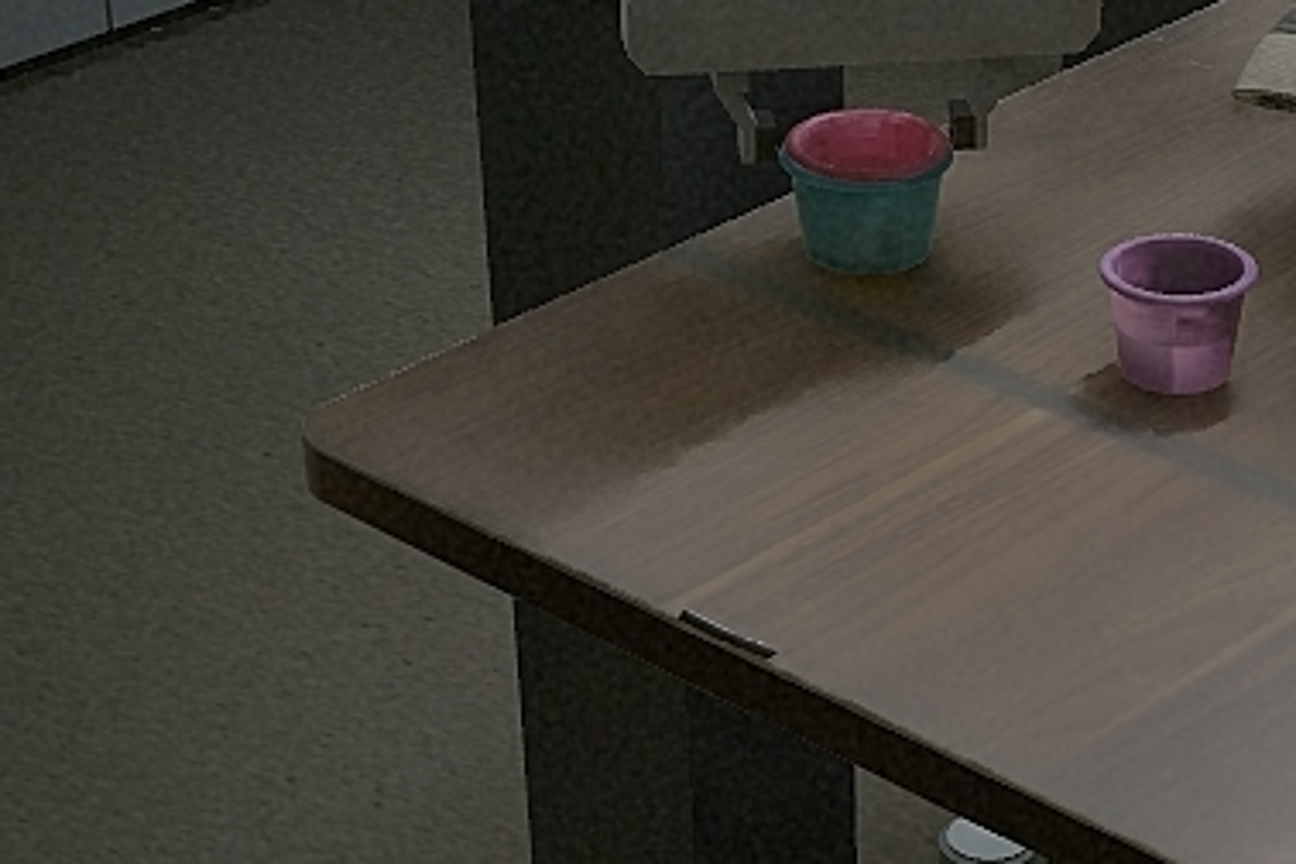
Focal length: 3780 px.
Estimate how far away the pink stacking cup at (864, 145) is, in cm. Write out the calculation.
Actual size ≈ 7.0 cm
Endpoints: (786, 145), (949, 145)
Size in pixels = 949 − 786 = 163 px
Distance from the camera = focal length × actual size / size in pixels = 3780 × 7.0 / 163 = 162.3 cm
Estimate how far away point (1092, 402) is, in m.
1.544
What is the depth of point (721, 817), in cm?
220.7
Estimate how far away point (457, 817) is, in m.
2.815
